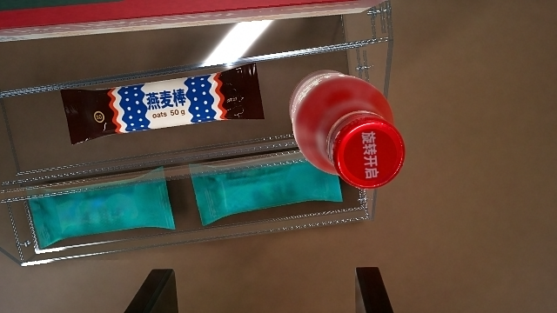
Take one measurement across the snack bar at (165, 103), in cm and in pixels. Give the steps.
Real size ≈ 13.9 cm
Edge pixels: (67, 117), (260, 90)
Size in the image = √((260 − 67)² + (117 − 90)²) = 195 px
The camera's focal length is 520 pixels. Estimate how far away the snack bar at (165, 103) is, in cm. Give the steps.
Depth = focal length × real size / size in the image = 520 × 13.9 / 195 = 37.1 cm
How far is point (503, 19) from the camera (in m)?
0.441
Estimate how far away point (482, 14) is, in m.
0.441
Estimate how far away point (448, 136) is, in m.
0.461
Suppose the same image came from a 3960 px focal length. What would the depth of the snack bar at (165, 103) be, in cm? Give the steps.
Depth = focal length × real size / size in the image = 3960 × 13.9 / 195 = 282.3 cm
